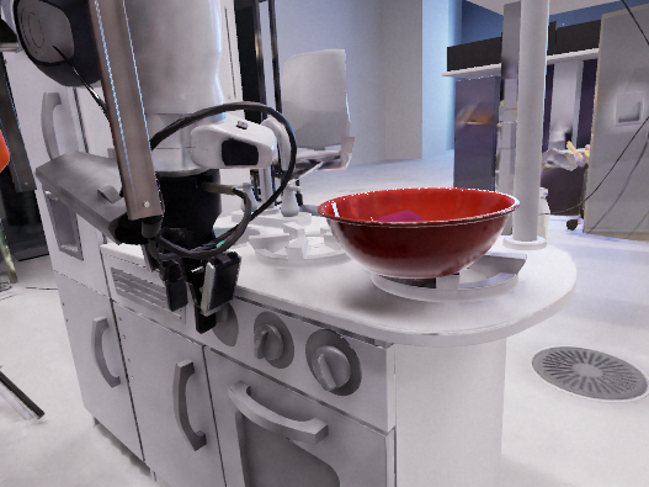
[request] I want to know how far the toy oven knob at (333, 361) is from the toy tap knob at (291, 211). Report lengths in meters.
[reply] 0.351m
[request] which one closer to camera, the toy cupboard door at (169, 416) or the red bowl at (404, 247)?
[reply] The red bowl
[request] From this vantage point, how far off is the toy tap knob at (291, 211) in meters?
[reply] 0.668m
